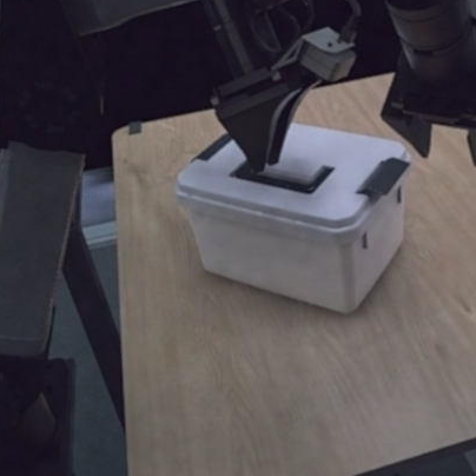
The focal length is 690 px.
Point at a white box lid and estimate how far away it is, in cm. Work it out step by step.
Position in the image: (321, 165)
Opposite edges: (190, 161), (390, 197)
Apparent size = sqrt((390 - 190)^2 + (197 - 161)^2) = 203 px
True size: about 24.4 cm
Depth = focal length * true size / apparent size = 690 * 24.4 / 203 = 82.9 cm
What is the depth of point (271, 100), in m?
0.693
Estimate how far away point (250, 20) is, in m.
0.689
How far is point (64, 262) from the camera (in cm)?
106.5
